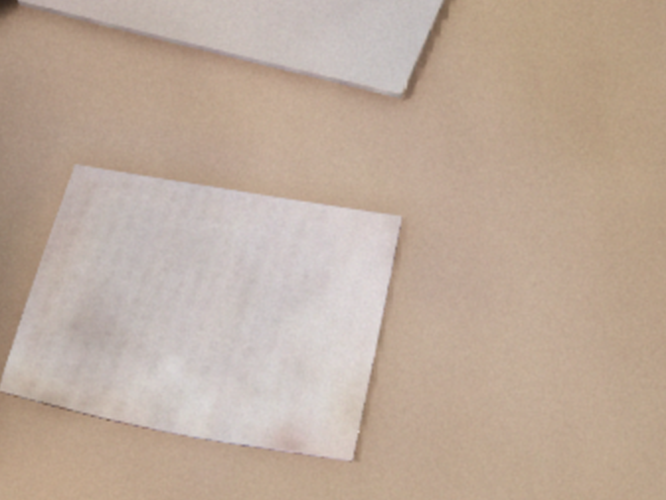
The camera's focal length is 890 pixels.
- Quick sanity check: the white paper slip at column 305, row 287 more than 14 centimeters out from the camera?
A: Yes
B: No
- A
- Tell me the depth offset from the surface at column 633, row 273 to the surface at column 449, row 12.
A: 8.7 centimeters
B: 5.4 centimeters
- B
- For this image, is the camera closer to the surface at column 380, row 48 or not, when compared with the surface at column 583, row 303?
A: Yes
B: No
- B
- For this image, determine the depth of the surface at column 99, row 354.
A: 57.7 centimeters
B: 12.4 centimeters
C: 26.7 centimeters
D: 5.7 centimeters
- C
- Find the real distance, not the image one, between the surface at column 583, row 303 and the white paper slip at column 305, row 287.
A: 20.6 centimeters
B: 8.5 centimeters
C: 13.2 centimeters
D: 32.0 centimeters
- B
- distance from camera to the surface at column 633, row 200?
A: 18.5 centimeters
B: 44.2 centimeters
C: 28.6 centimeters
- C
